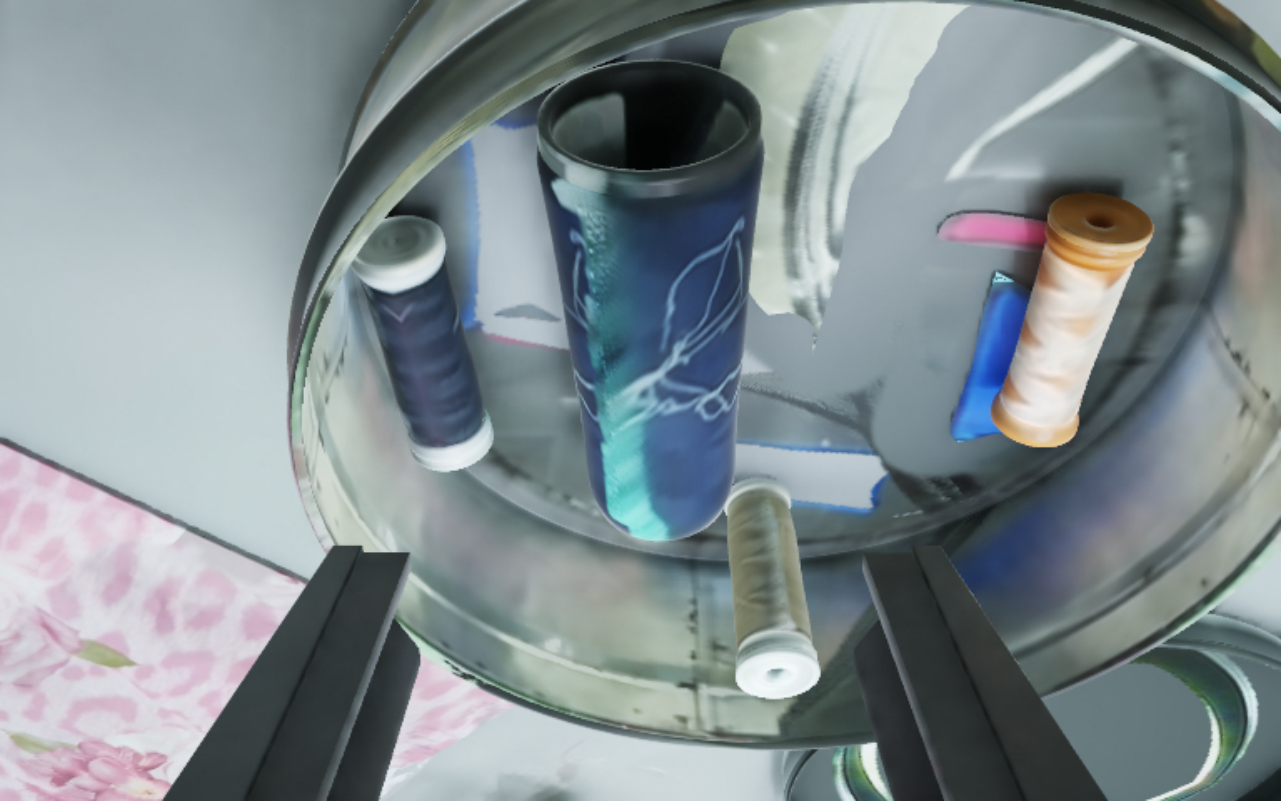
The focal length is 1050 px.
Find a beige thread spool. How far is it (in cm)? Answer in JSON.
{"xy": [784, 618], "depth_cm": 24.3}
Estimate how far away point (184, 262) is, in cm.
23.1
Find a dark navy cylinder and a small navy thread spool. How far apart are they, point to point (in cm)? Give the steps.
Dark navy cylinder: at (629, 196), depth ≈ 17.1 cm
Small navy thread spool: at (392, 281), depth ≈ 20.6 cm
Difference in the image plane ≈ 4.8 cm
Depth difference = 20.6 - 17.1 = 3.5 cm
Distance = sqrt(difference in the image plane^2 + depth difference^2) = sqrt(4.8^2 + 3.5^2) = 5.9 cm
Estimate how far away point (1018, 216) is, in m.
0.22
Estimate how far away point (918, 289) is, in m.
0.23
